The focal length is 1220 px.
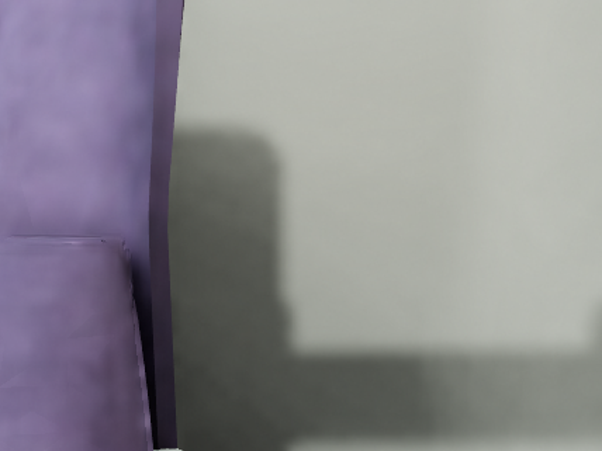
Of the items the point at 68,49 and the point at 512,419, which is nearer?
the point at 68,49

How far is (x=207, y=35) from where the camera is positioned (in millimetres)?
156

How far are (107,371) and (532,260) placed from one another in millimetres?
102

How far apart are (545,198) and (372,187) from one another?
23mm

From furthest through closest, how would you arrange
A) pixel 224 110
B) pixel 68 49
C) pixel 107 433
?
pixel 224 110
pixel 68 49
pixel 107 433

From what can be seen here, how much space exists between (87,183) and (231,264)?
0.254 ft

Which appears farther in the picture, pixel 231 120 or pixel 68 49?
pixel 231 120

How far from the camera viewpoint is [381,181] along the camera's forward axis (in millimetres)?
160

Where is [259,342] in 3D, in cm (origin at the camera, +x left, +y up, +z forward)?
(0.5, -1.5, 16.2)

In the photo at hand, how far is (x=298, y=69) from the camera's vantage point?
6.20 inches

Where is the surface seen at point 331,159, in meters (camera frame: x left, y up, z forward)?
(-0.004, 0.009, 0.159)

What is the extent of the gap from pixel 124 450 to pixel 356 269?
0.095 meters

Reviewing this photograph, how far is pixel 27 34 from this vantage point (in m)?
0.091

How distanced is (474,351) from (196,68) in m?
0.053

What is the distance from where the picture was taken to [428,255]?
0.162m

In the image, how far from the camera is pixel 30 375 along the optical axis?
68mm

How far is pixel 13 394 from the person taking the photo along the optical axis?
67 mm

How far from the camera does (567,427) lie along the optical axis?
0.550 feet

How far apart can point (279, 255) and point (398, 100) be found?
0.082 feet

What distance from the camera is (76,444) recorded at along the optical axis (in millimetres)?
66

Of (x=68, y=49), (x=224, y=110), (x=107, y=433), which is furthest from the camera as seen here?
(x=224, y=110)

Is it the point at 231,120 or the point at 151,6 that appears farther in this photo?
the point at 231,120

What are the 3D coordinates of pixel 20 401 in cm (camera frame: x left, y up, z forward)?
(1.6, -1.0, 6.7)
